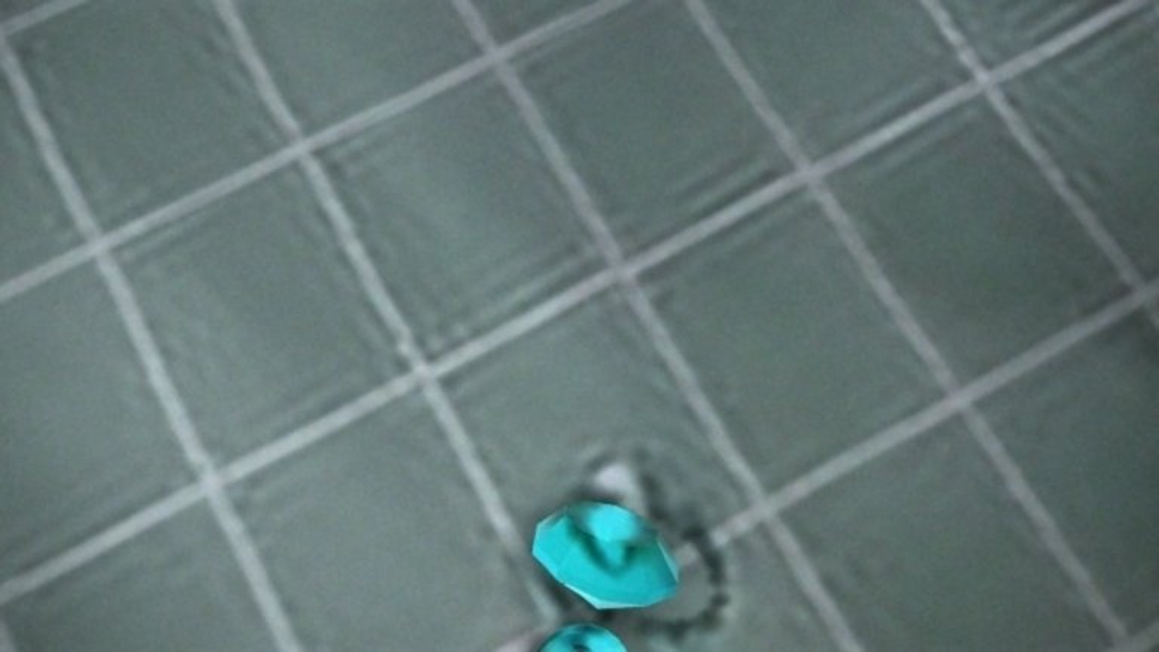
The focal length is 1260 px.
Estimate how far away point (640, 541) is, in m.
0.188
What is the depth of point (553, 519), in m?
0.193
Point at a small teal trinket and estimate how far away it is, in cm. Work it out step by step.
Position in the image: (578, 542)
Opposite edges: (552, 514), (668, 597)
Size in the image = sqrt((668 - 552)^2 + (597 - 514)^2) = 143 px
True size ≈ 2.2 cm
Depth = focal length * true size / size in the image = 1260 * 2.2 / 143 = 19.4 cm
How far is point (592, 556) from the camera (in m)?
0.184
